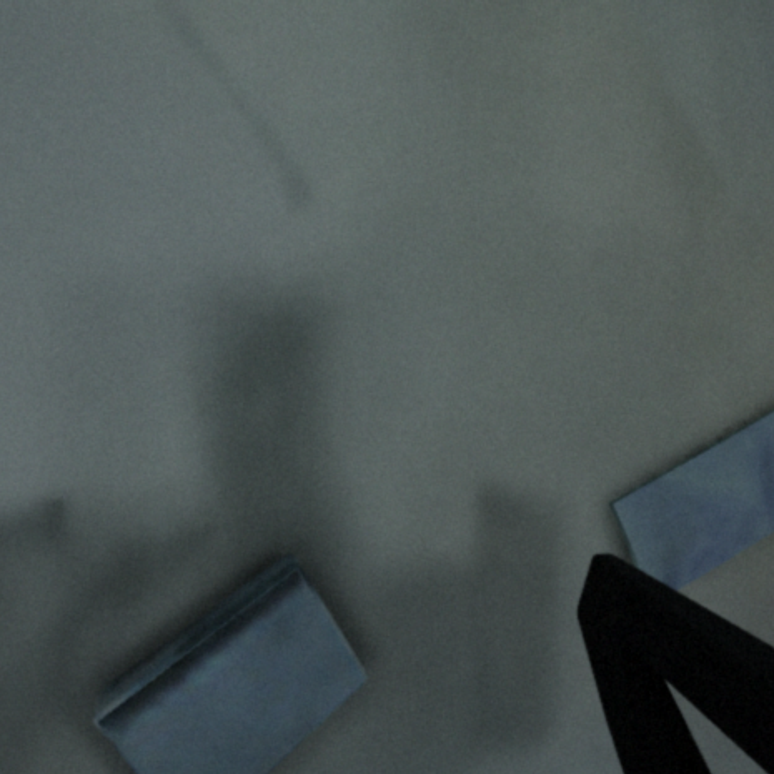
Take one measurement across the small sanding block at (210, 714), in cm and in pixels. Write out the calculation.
True size ≈ 5.7 cm
Edge pixels: (134, 770), (336, 623)
Apparent size = sqrt((336 - 134)^2 + (770 - 623)^2) = 250 px
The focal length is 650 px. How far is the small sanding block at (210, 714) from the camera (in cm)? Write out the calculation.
Distance = focal length * true size / apparent size = 650 * 5.7 / 250 = 14.8 cm
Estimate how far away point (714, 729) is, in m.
0.201
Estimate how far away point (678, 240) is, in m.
0.180
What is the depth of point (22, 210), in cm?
14.1
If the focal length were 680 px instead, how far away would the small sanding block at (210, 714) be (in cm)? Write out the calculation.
Distance = focal length * true size / apparent size = 680 * 5.7 / 250 = 15.5 cm
